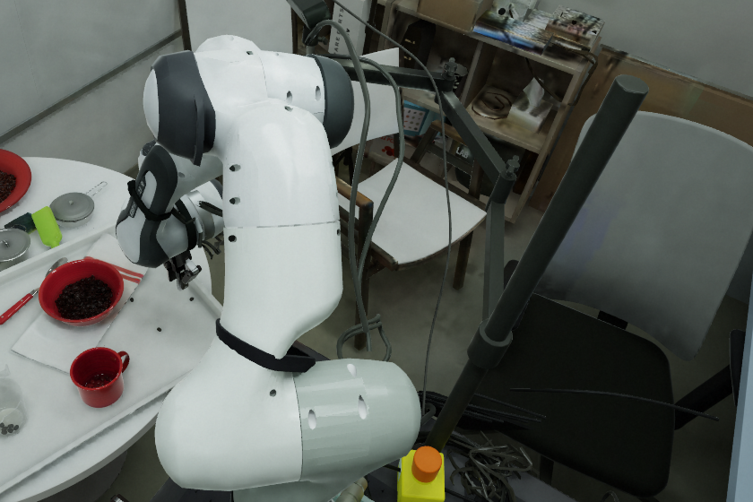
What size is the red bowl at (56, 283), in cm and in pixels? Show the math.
Physical size ≈ 16.3 cm
Opposite edges: (38, 292), (122, 292)
Size in pixels = 122 − 38 = 84 px
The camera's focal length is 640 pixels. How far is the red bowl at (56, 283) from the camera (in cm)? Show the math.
Distance from the camera = focal length × physical size ÷ size in pixels = 640 × 16.3 ÷ 84 = 124.2 cm
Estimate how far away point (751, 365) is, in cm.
142.3
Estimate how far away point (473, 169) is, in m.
2.118
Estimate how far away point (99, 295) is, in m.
1.348
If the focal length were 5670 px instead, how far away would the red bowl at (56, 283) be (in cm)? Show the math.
Distance from the camera = focal length × physical size ÷ size in pixels = 5670 × 16.3 ÷ 84 = 1100.2 cm
